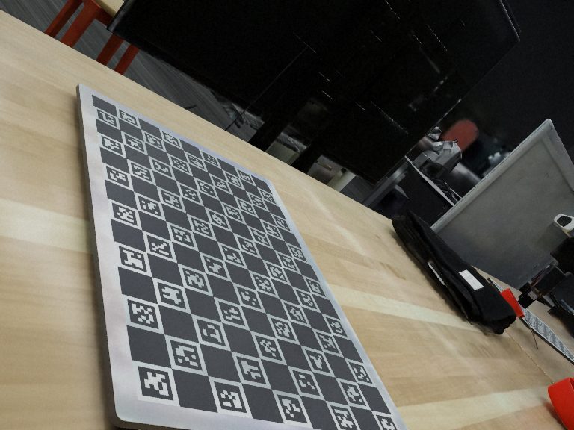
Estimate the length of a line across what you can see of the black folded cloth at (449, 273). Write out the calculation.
Actual size ≈ 27.6 cm
Opposite edges: (394, 217), (505, 329)
Apparent size = √((505 - 394)² + (329 - 217)²) = 158 px
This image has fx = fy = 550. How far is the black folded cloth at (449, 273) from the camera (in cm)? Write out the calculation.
Depth = focal length × actual size / apparent size = 550 × 27.6 / 158 = 96.1 cm
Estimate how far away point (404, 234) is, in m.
0.937
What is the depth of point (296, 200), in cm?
67.5
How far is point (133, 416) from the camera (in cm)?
21.1
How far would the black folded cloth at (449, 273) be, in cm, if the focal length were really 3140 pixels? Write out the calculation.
Depth = focal length × actual size / apparent size = 3140 × 27.6 / 158 = 548.5 cm
